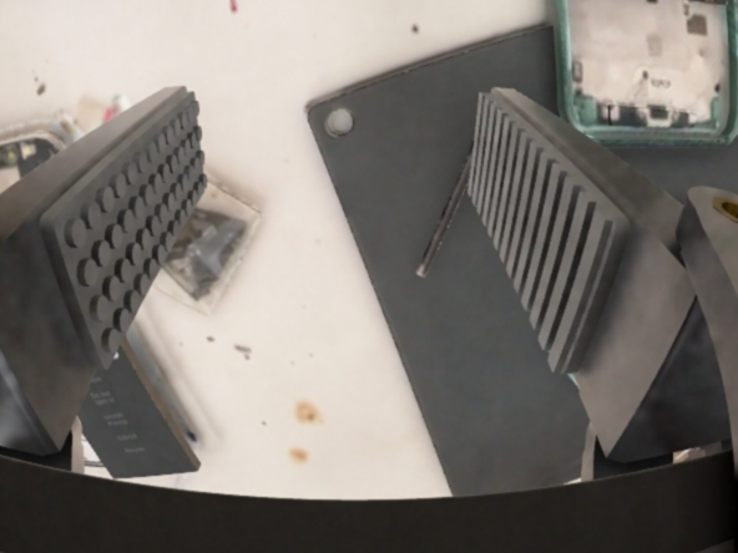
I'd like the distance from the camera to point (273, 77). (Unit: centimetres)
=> 13.8 cm
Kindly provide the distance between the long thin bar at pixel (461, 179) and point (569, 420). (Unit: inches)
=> 4.4 in
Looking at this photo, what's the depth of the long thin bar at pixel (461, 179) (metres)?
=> 0.145 m
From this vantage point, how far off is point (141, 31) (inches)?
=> 5.1 in
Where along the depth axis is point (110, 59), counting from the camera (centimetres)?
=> 13.4 cm
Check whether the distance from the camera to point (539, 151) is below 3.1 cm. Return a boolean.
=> False
